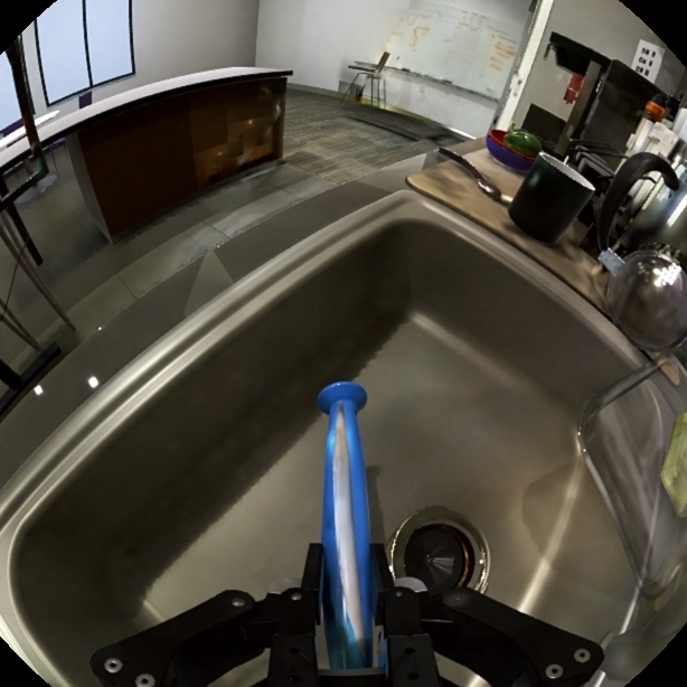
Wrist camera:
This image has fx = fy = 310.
> Straight-line distance, the pitcher at pixel (656, 213) to the utensil at pixel (450, 153)?
337 millimeters
> Straight-line distance, the purple bowl at pixel (501, 154) to the clear plastic container at pixel (628, 467)?
579 millimeters
> Straight-line distance, pixel (171, 185) to the dark mug at pixel (548, 222)?
1892 millimeters
> Straight-line distance, the blue dish brush at pixel (340, 450) to pixel (206, 222)?
1830 millimeters
> Straight-line distance, pixel (233, 344) to pixel (478, 363)?
294 millimeters
> Straight-line distance, pixel (532, 609) to pixel (477, 570)?
82 millimeters
